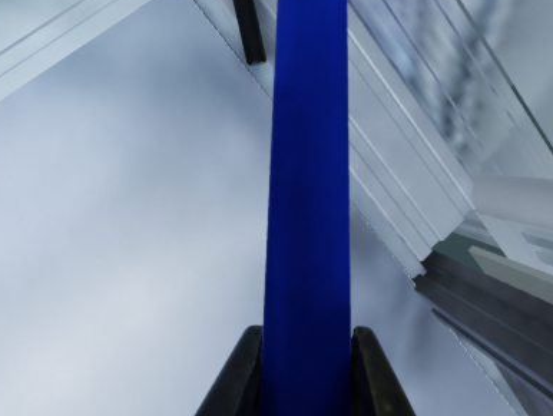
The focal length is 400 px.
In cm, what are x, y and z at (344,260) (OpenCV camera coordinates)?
(1.5, 1.0, 8.5)

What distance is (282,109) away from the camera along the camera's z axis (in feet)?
0.29

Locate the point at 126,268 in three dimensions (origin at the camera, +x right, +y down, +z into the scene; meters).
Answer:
(-0.072, 0.028, 0.215)

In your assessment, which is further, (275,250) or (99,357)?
(99,357)

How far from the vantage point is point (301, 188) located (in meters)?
0.09

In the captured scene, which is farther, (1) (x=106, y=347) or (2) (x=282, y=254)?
(1) (x=106, y=347)

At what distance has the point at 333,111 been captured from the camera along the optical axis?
89 mm

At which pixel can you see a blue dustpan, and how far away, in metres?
(300, 297), 0.082 metres

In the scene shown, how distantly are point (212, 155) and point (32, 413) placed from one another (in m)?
0.15

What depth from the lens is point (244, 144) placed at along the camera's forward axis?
0.21 metres

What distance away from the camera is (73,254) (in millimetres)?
210

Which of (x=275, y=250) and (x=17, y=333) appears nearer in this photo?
(x=275, y=250)

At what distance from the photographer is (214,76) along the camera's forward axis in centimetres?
20.6

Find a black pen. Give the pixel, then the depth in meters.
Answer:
[245, 23], 0.197 meters

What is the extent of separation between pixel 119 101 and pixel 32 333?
11.7 centimetres

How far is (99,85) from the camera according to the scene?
0.653 ft

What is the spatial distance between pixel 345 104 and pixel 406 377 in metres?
0.21

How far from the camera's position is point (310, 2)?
0.09m

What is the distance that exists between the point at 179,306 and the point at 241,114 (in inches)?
4.10
